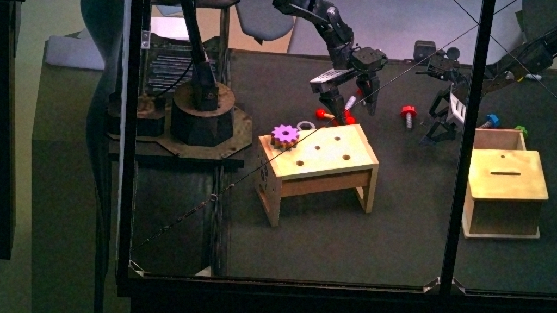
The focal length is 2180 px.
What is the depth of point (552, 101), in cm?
461.9
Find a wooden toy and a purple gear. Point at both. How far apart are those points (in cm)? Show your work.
Wooden toy: at (316, 164), depth ~ 419.6 cm
Purple gear: at (283, 139), depth ~ 420.3 cm
Offset in the image plane ~ 8.0 cm
Depth offset = 420.3 - 419.6 = 0.7 cm
Straight-line distance = sqrt(offset in the image plane**2 + depth offset**2) = sqrt(8.0**2 + 0.7**2) = 8.0 cm
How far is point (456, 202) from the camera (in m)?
3.96
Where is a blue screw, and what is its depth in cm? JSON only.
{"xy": [492, 122], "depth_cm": 451.3}
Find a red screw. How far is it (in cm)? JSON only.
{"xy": [406, 113], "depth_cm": 451.8}
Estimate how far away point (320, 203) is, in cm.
430.5
